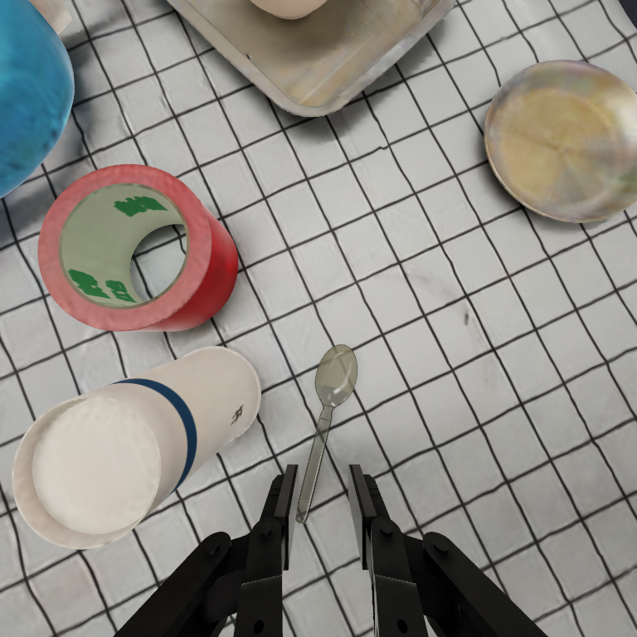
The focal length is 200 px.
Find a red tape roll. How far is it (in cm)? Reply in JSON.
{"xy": [90, 291], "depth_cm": 12.0}
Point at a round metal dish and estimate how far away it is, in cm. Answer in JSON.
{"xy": [581, 152], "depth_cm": 16.6}
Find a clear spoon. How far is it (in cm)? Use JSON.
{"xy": [334, 392], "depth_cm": 15.0}
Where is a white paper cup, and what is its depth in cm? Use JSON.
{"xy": [98, 494], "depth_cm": 7.3}
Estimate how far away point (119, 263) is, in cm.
14.9
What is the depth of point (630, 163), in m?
0.16
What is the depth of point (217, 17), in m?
0.17
